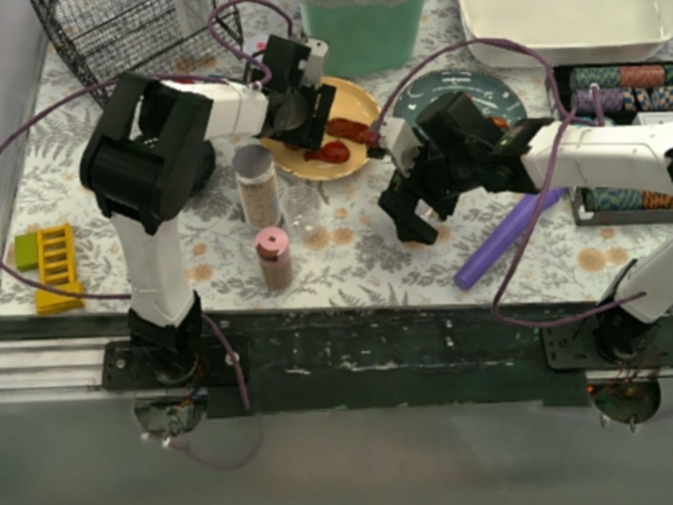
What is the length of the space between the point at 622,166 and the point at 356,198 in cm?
48.7

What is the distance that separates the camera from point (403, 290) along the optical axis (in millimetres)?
1065

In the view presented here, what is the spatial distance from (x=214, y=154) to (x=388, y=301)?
364mm

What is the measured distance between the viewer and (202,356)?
101.3 cm

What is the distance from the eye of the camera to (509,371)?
3.310 ft

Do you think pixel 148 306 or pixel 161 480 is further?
pixel 161 480

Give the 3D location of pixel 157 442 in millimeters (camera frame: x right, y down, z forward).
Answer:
(-238, 251, 973)

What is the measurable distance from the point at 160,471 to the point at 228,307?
24.0 cm

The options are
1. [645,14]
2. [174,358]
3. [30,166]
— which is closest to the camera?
[174,358]

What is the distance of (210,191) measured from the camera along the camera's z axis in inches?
45.10

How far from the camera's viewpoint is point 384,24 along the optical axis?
113.6 centimetres

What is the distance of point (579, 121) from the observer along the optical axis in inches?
30.85

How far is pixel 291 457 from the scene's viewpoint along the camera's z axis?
3.160 feet

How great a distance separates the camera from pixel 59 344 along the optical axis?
1039 millimetres

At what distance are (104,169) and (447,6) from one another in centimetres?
84.3

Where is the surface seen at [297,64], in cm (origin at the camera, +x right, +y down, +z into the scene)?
(-5.2, -24.8, 95.8)

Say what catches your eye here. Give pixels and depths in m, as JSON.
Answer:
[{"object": "black wire basket", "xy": [83, 77], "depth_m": 1.173}, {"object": "tall seasoning jar", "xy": [260, 204], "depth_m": 1.042}, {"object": "purple cylinder", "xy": [502, 245], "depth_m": 1.063}, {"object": "yellow toy", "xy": [24, 257], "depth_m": 1.072}]
